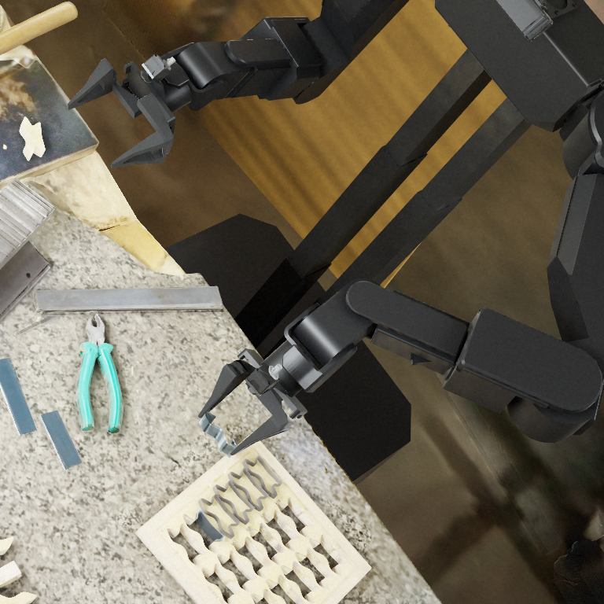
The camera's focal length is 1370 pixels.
What is the depth value of the flat steel bar located at column 63, row 299? Use metres.
1.73 metres.
Depth ordering question: the green handled pliers located at column 86, row 351 in front of the spot at column 359, row 414 relative to the camera? (yes/no)
Yes.
How long would a straight line from the wooden board located at column 265, row 487 to the hammer located at column 58, row 12 be? Use metres.
0.75 metres.
